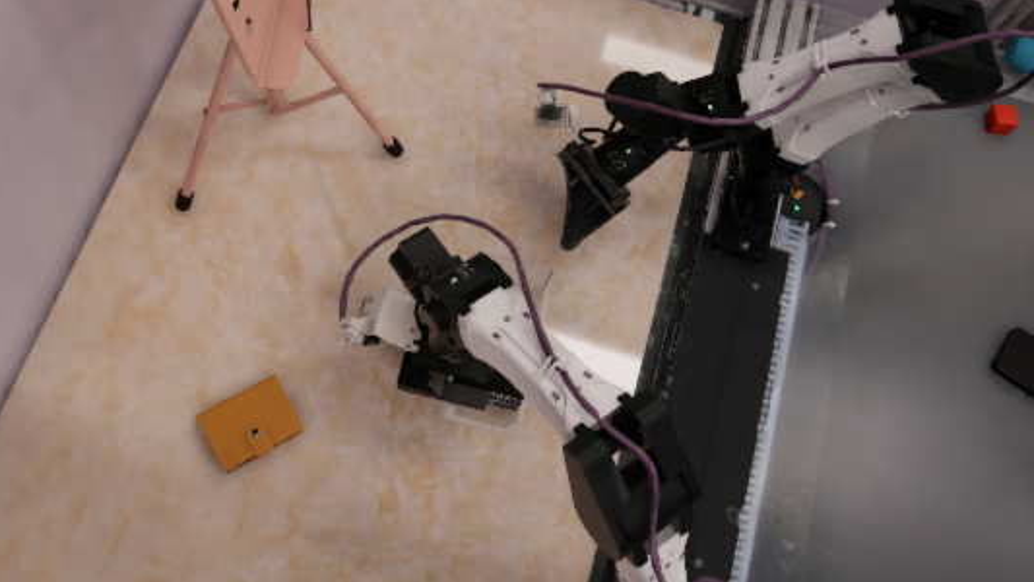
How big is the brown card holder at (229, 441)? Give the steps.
Physical size ≈ 10.2 cm
Edges: (211, 446), (290, 403)
Size in the image = √((290 − 211)² + (446 − 403)²) = 90 px
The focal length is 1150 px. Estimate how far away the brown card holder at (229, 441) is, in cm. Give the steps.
Depth = focal length × physical size ÷ size in the image = 1150 × 10.2 ÷ 90 = 130.3 cm
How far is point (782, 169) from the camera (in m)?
1.382
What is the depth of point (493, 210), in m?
1.482
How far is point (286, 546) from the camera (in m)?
1.293
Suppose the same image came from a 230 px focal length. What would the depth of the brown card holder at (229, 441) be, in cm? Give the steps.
Depth = focal length × physical size ÷ size in the image = 230 × 10.2 ÷ 90 = 26.1 cm
